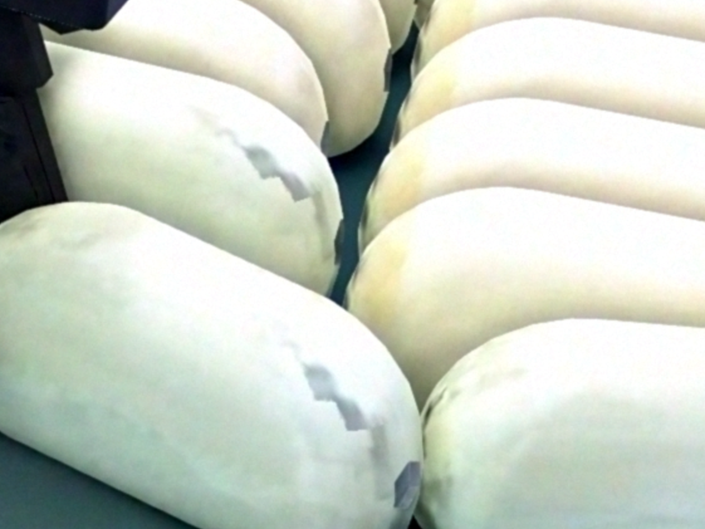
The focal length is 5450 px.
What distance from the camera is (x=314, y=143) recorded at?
1.040 metres

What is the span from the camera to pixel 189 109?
100.2 cm

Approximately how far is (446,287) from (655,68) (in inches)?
3.17

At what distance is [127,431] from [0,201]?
58 millimetres

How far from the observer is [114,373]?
95.8 cm

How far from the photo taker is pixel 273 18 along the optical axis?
105.6cm

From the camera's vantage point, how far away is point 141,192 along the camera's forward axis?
1003 millimetres

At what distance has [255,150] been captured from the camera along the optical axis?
1001 millimetres

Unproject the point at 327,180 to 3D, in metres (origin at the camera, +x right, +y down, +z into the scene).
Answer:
(-0.005, -0.016, 1.011)

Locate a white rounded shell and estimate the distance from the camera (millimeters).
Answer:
(172, 396), 953 millimeters

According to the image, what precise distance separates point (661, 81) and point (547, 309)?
0.074 meters

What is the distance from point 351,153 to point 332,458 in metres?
0.149

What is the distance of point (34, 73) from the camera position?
3.219 feet

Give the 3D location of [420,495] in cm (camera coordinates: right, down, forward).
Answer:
(1.2, 4.1, 96.2)

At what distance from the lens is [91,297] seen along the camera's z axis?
0.957 m
